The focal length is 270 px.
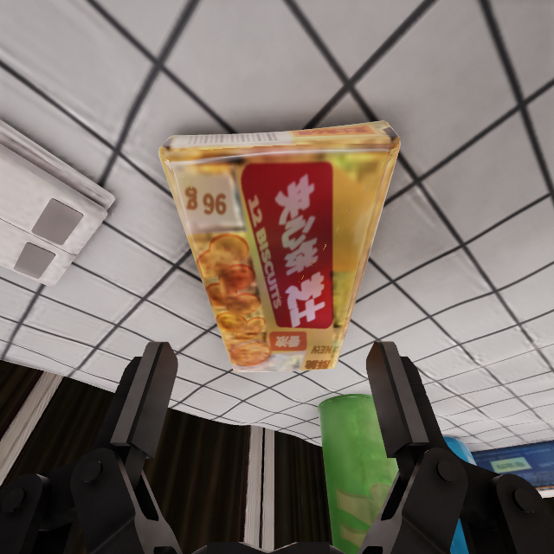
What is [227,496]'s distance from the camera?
51.1 centimetres

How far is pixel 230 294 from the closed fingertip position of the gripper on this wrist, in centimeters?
3.0

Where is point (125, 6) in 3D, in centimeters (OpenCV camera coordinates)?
(-4.2, -7.5, 7.6)

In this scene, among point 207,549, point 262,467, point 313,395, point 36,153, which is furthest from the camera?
point 262,467

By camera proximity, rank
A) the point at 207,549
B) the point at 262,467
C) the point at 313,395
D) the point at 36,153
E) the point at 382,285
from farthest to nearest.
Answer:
the point at 262,467, the point at 313,395, the point at 382,285, the point at 36,153, the point at 207,549

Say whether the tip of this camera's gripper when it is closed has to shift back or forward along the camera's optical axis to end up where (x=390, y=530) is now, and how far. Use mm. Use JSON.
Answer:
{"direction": "back", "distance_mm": 51}

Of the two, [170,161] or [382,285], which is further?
[382,285]

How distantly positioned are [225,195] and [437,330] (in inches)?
6.79

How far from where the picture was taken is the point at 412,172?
111 millimetres

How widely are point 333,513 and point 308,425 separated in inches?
4.51

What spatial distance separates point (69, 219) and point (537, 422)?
1.595ft

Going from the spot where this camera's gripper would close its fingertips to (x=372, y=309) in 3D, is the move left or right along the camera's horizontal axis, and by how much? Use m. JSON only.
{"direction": "right", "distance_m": 0.063}

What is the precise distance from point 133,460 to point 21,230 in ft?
0.338

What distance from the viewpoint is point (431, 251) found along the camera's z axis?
0.140 meters

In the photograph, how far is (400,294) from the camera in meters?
0.165

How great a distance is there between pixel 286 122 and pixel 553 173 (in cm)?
11.2

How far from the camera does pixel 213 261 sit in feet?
0.385

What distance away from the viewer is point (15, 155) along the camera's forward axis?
3.77 inches

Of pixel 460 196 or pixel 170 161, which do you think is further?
pixel 460 196

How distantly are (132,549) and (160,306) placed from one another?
125 millimetres

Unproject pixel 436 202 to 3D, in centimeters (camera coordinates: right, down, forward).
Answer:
(7.0, -3.3, 12.0)

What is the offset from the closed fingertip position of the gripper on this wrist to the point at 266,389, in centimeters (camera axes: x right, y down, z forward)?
(-0.8, 7.8, 13.7)

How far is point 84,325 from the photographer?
0.611 feet

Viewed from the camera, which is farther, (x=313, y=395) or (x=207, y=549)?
(x=313, y=395)

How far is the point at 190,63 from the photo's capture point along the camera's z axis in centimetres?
8.6

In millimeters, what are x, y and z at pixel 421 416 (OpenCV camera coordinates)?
(49, 48, 93)

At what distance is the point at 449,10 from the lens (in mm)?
78
